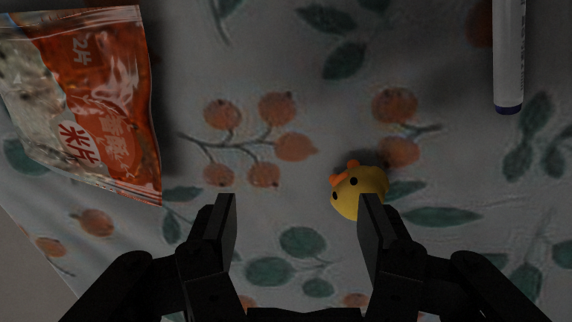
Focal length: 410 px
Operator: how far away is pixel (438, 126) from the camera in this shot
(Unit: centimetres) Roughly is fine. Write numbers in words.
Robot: Twenty-two centimetres.
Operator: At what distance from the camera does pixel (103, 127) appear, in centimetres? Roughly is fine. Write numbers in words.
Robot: Twenty-two centimetres.
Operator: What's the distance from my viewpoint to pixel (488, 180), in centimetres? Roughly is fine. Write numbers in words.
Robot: Twenty-four centimetres.
